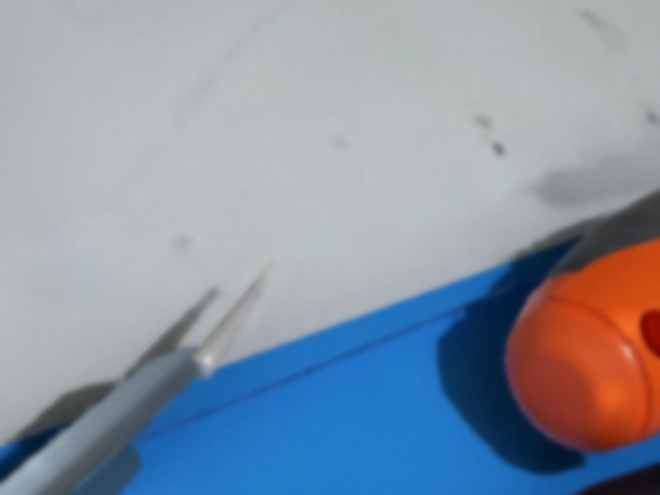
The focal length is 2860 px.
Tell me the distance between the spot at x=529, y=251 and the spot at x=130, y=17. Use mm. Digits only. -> 63
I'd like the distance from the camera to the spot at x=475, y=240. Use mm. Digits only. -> 389
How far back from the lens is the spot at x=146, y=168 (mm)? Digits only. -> 369
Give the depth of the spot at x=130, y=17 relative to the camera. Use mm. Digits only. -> 382
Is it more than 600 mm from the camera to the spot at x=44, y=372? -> no
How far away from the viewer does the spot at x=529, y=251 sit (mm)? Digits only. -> 393
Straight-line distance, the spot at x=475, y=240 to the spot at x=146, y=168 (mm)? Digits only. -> 49
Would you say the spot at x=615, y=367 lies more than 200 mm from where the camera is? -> yes
